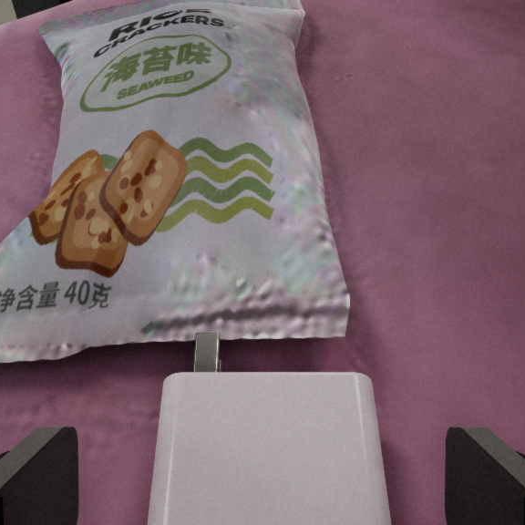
In the left-right direction, the white snack bag located at (135,193) is displaced from the claw by 3.8 cm to the left.
Along the gripper's pointing direction, the white snack bag located at (135,193) lies ahead of the fingertips by 6.5 cm.
The estimated depth of point (95,288) from the camera is 18.4 cm.
Only counting the approach direction, point (146,407) is forward of the fingertip plane by 4.4 cm.
The left-right offset of point (146,407) with respect to the end effector is 3.2 cm to the left.
Relative to where the gripper currently aims, point (45,242) lies 6.4 cm to the left and 4.6 cm up.
